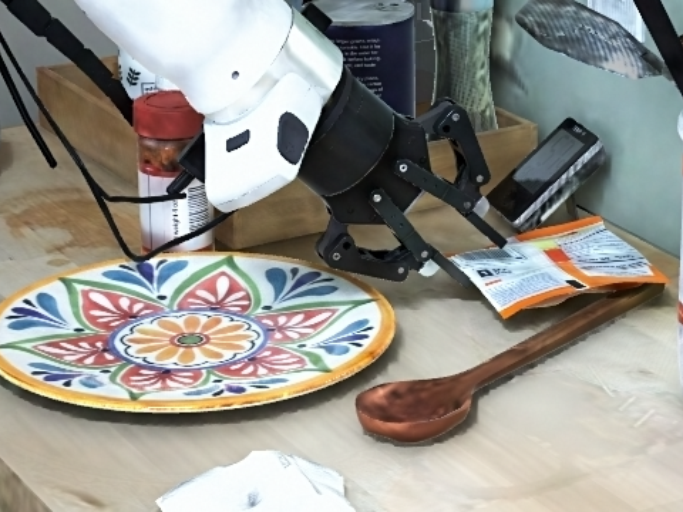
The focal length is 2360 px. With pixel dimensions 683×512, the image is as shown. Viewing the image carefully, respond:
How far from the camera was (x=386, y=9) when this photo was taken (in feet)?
5.731

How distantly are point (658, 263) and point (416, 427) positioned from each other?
351 mm

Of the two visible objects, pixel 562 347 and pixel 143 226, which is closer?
pixel 562 347

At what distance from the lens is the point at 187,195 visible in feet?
5.399

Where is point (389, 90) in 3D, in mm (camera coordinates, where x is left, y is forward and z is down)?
(-35, 1735, -122)

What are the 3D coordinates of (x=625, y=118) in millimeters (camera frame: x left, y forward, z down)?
(-205, 1703, -99)

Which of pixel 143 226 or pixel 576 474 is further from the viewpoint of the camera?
pixel 143 226

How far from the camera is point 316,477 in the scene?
1.316m

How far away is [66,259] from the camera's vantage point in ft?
5.539

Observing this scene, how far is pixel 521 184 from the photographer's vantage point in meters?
1.731

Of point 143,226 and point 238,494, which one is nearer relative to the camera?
point 238,494

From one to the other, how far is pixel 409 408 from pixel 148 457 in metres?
0.161

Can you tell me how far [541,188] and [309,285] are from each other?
0.705 feet

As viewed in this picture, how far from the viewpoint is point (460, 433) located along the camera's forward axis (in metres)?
1.396

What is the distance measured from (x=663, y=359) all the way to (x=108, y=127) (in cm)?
55.7

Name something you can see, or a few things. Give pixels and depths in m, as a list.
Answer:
- colourful patterned plate [121, 333]: 1.539 m
- wooden spoon [379, 411]: 1.410 m
- snack packet [514, 270]: 1.579 m
- grey utensil [596, 49]: 1.406 m
- black utensil [659, 26]: 1.312 m

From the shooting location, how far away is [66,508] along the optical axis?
1314 mm

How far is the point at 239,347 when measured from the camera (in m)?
1.514
